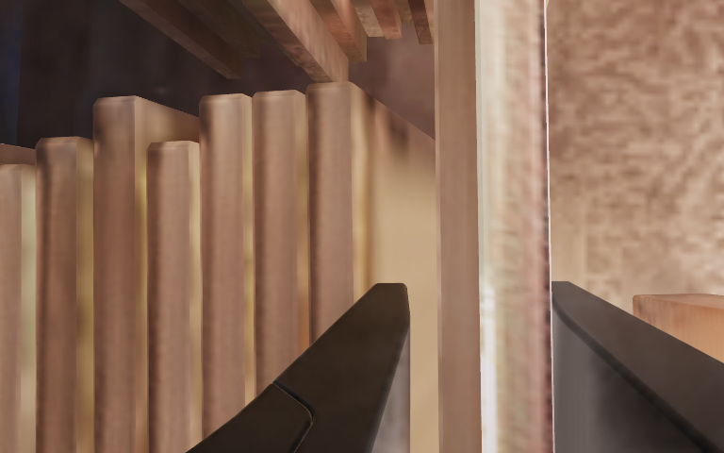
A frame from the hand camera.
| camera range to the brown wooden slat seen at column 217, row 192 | 4.8 inches |
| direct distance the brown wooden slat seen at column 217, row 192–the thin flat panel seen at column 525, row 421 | 2.3 inches |
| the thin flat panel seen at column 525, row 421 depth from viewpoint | 3.3 inches |
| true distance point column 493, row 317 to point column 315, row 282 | 1.7 inches |
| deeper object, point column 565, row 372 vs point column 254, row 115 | point column 254, row 115 |
